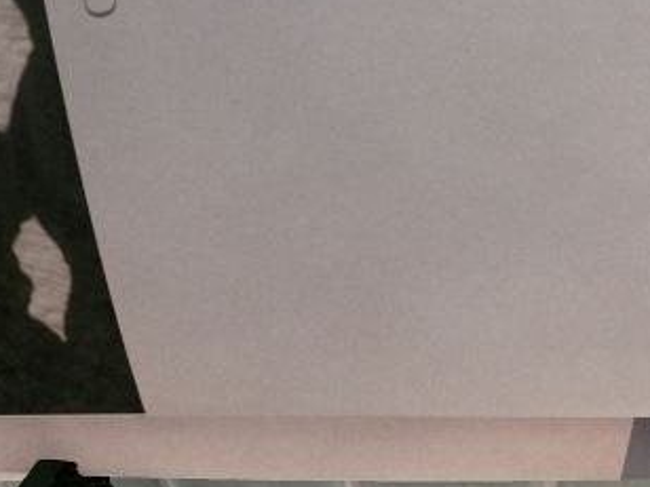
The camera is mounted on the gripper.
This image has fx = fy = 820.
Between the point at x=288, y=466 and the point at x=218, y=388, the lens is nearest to the point at x=218, y=388.
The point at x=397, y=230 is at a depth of 7.8 cm.
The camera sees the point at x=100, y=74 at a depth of 7.4 cm.
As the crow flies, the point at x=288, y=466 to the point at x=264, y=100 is 5.8 cm.
